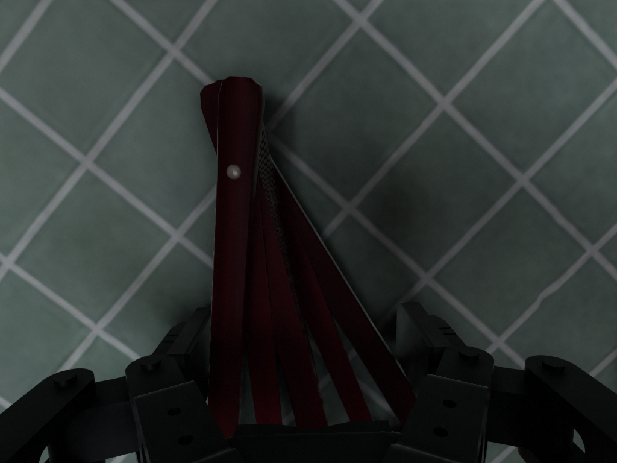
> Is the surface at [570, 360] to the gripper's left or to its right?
right
